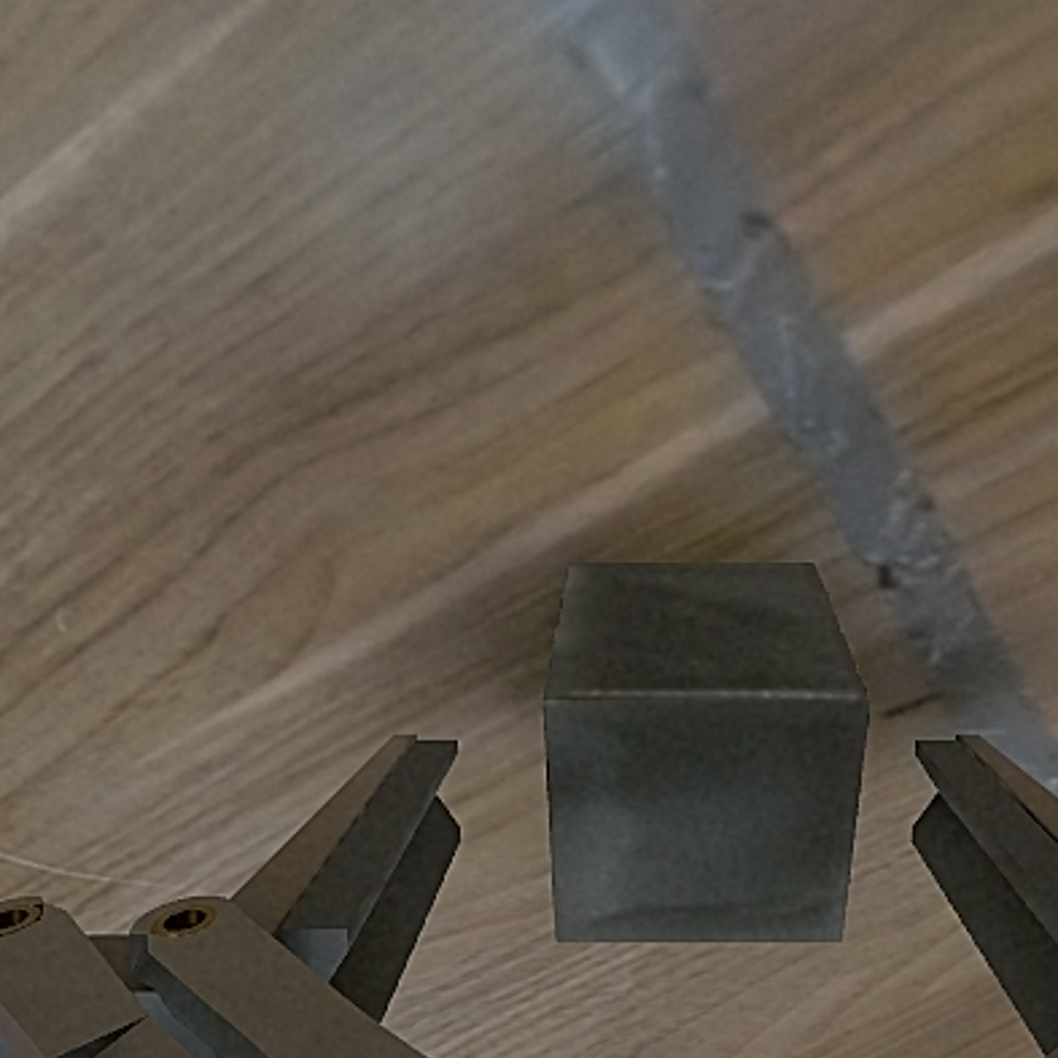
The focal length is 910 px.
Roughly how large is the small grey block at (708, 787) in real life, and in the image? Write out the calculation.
True size: about 7.4 cm
Edge pixels: (708, 563), (708, 941)
Size in the image = 941 - 563 = 378 px
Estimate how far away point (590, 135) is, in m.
0.166
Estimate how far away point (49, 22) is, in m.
0.158
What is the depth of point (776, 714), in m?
0.151
